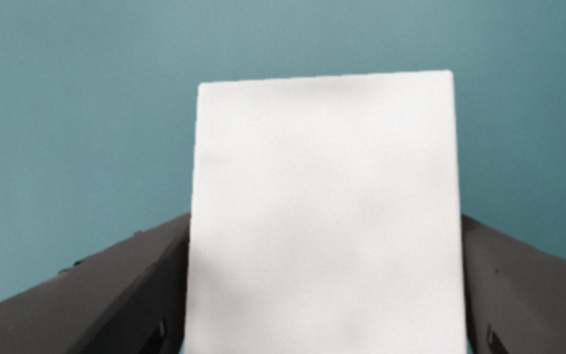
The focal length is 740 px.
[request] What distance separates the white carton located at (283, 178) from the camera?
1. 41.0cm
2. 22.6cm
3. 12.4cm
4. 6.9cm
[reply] 3. 12.4cm
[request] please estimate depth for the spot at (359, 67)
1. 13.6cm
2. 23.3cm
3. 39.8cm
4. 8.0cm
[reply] 2. 23.3cm
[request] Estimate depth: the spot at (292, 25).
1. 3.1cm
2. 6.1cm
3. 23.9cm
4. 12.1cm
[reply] 3. 23.9cm
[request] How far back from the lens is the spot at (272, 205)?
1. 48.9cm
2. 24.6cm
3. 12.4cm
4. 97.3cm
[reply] 3. 12.4cm
